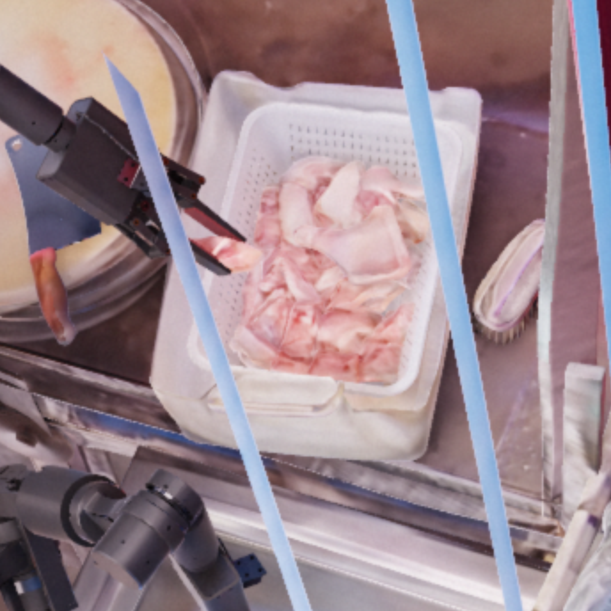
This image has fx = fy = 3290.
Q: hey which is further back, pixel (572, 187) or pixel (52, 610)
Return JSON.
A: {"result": "pixel (52, 610)"}
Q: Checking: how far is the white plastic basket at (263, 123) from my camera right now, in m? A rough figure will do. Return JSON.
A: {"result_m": 3.6}
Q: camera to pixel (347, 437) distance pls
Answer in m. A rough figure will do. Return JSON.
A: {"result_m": 3.4}
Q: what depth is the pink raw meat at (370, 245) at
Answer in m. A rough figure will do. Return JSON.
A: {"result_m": 3.5}
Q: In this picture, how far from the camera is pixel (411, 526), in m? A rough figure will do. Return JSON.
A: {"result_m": 3.7}
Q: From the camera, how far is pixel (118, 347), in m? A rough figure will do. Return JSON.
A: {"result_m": 3.6}
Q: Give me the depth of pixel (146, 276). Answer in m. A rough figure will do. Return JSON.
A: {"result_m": 3.6}
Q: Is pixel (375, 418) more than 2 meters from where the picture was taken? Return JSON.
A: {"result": true}
